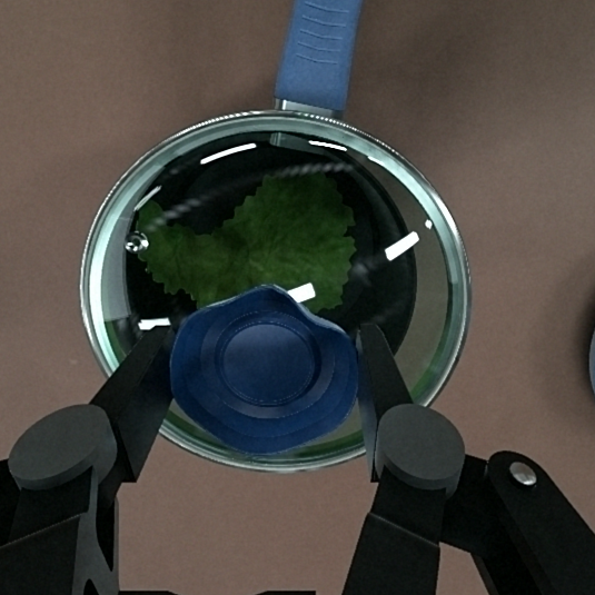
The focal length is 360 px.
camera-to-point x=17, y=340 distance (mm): 305
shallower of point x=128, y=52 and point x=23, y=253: point x=128, y=52
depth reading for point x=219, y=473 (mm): 353
